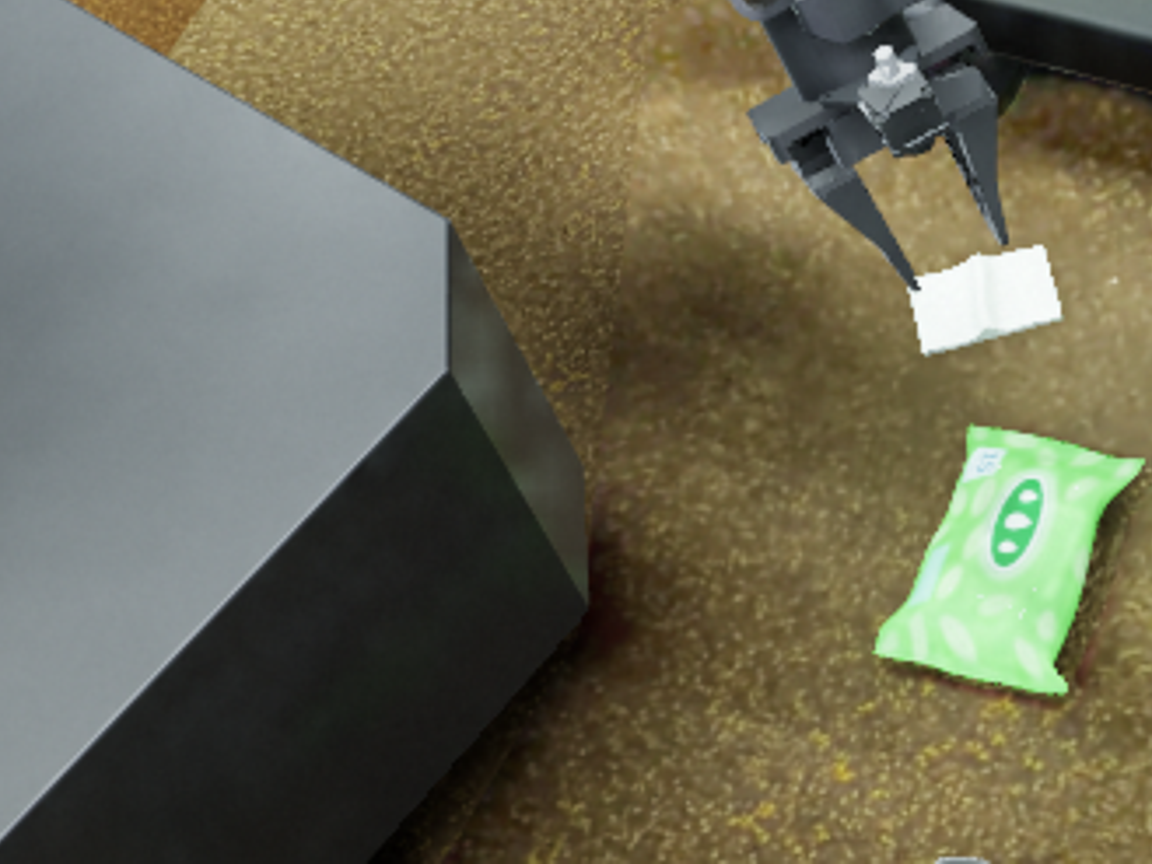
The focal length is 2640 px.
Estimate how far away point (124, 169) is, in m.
1.271
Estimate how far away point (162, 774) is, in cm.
110.8
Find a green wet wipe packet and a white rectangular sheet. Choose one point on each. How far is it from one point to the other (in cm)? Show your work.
Green wet wipe packet: at (1027, 603), depth ≈ 126.4 cm
White rectangular sheet: at (1027, 292), depth ≈ 141.2 cm
Gap in the image plane ≈ 14.7 cm
Depth gap = 141.2 - 126.4 = 14.8 cm
Total distance = √(gap in the image plane² + depth gap²) = √(14.7² + 14.8²) = 20.9 cm
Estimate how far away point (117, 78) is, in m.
1.313
